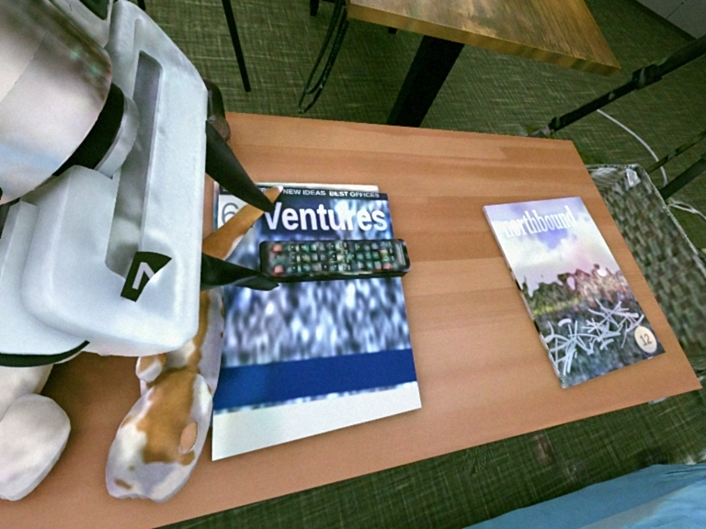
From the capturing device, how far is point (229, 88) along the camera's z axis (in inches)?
40.99

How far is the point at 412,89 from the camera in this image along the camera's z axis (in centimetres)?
72.3

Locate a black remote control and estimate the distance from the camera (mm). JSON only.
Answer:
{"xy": [273, 259], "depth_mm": 321}

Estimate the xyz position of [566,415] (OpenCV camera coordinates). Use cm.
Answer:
(25.1, 17.8, 36.6)

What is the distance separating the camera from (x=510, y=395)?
35.8 cm

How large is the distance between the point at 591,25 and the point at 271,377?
2.709 feet

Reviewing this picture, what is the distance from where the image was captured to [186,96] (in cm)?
21.1

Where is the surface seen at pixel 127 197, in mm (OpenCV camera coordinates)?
(-111, -33, 153)

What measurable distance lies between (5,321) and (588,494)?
3.301 feet

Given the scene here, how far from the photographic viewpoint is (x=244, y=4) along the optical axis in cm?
122.9

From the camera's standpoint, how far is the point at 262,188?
37.0cm

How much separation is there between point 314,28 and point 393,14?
41.58 inches

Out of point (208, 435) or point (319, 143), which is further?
point (319, 143)

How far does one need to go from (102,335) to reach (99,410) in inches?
7.68

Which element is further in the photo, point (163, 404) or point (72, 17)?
point (163, 404)

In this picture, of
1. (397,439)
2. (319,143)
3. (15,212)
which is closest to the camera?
(15,212)

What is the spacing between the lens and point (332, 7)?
1.36 metres

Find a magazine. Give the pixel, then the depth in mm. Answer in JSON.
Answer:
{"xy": [547, 259], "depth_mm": 448}

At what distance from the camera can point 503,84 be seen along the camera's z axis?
1.46 m
